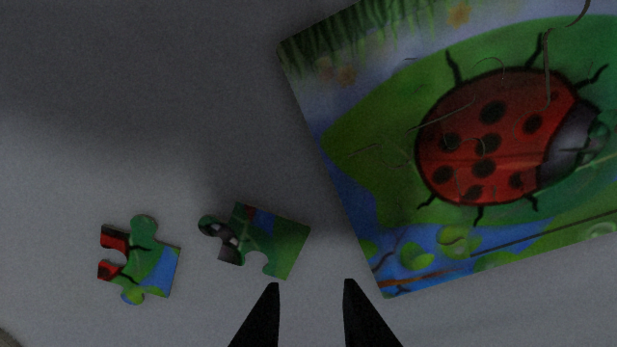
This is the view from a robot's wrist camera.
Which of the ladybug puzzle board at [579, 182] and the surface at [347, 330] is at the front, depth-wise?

the surface at [347, 330]

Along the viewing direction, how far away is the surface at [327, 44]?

3.9 in

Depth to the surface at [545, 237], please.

5.4 in

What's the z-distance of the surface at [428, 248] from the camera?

5.5 in

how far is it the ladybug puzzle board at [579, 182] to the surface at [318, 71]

5.3 in

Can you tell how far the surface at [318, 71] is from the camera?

4.1 in

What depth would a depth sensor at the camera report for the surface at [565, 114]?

4.3 in

